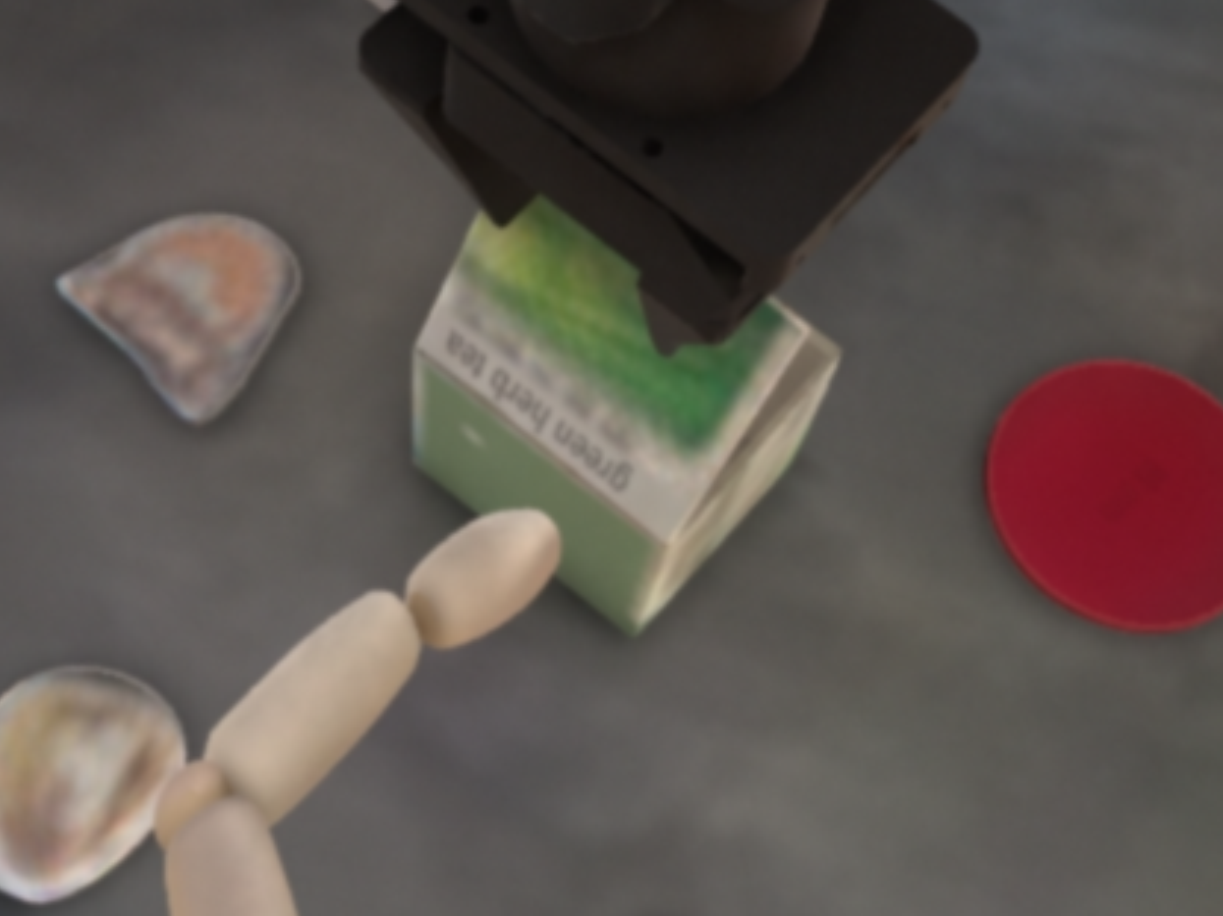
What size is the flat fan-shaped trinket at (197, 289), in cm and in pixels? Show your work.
Real size ≈ 5.8 cm
Edges: (129, 355), (262, 227)
Size in pixels = √((262 - 129)² + (355 - 227)²) = 185 px
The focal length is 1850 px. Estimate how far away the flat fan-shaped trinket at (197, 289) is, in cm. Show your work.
Distance = focal length · real size / size in pixels = 1850 · 5.8 / 185 = 58.0 cm
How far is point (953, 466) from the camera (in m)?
0.56
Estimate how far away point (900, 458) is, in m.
0.56
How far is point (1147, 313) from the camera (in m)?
0.58
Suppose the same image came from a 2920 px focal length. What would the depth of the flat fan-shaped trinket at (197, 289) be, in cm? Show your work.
Distance = focal length · real size / size in pixels = 2920 · 5.8 / 185 = 91.5 cm
